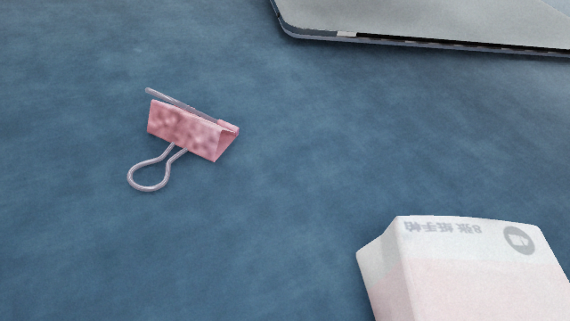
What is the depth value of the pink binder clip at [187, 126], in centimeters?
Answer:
13.5 centimeters
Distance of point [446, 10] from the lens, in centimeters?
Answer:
27.8 centimeters
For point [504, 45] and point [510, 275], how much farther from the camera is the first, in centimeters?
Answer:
16.1 centimeters
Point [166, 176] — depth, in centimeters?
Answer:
12.6 centimeters
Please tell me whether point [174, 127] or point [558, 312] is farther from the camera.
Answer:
point [174, 127]
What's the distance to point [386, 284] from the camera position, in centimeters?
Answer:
10.2 centimeters
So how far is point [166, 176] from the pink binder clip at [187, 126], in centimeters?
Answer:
2.2 centimeters
